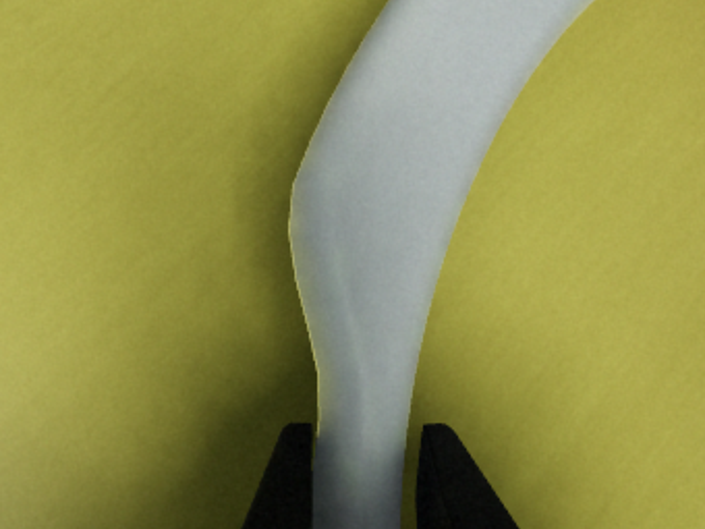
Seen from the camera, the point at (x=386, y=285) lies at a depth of 0.108m.
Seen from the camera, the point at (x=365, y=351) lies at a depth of 0.107m.
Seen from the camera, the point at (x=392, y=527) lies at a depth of 0.106m.
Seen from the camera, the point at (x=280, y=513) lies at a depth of 0.089m.
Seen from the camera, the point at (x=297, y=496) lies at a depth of 0.092m.
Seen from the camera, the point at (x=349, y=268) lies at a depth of 0.107m.
